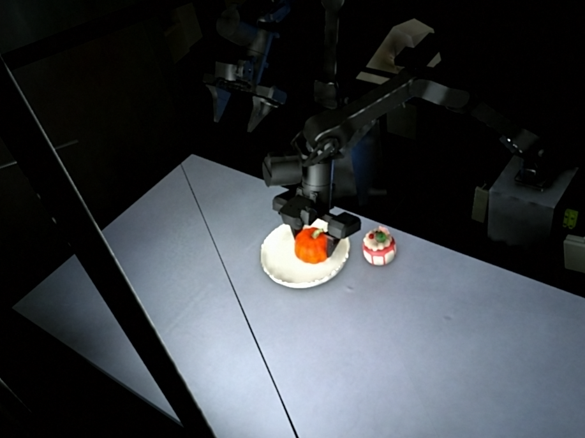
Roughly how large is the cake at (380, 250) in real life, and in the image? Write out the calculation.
Actual size ≈ 7.5 cm
Edges: (370, 230), (386, 263)
Size in the image = sqrt((386 - 370)^2 + (263 - 230)^2) = 37 px
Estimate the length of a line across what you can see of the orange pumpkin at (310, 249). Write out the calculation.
Actual size ≈ 7.6 cm
Edges: (309, 228), (311, 264)
Size in the image = sqrt((311 - 309)^2 + (264 - 228)^2) = 36 px
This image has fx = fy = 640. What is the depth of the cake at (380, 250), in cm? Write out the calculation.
Distance = focal length * actual size / size in the image = 640 * 7.5 / 37 = 129.7 cm
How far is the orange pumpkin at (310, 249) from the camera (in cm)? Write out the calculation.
Distance = focal length * actual size / size in the image = 640 * 7.6 / 36 = 135.1 cm
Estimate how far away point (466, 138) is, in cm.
268.4
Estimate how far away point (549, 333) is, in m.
1.147
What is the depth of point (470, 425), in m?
1.064
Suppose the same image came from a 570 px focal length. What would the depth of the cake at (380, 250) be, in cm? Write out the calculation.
Distance = focal length * actual size / size in the image = 570 * 7.5 / 37 = 115.5 cm
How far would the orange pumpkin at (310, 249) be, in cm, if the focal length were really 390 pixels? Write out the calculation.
Distance = focal length * actual size / size in the image = 390 * 7.6 / 36 = 82.3 cm
